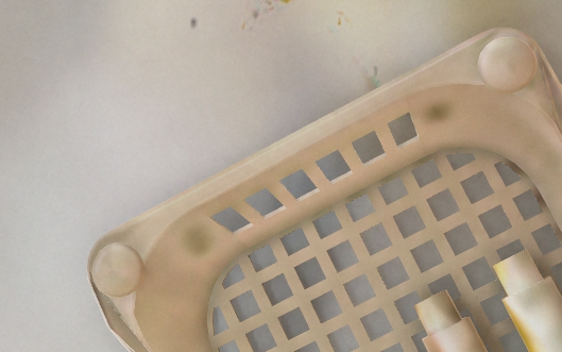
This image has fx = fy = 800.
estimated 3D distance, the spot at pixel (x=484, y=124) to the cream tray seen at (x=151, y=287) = 5.2 in
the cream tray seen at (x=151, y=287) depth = 11.5 in
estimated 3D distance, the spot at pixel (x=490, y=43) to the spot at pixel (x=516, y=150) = 1.8 in
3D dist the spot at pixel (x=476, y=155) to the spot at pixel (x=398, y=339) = 3.0 in
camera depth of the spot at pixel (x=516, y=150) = 11.4 in
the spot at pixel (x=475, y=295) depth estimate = 11.6 in
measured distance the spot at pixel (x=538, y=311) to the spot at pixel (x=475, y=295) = 1.1 in
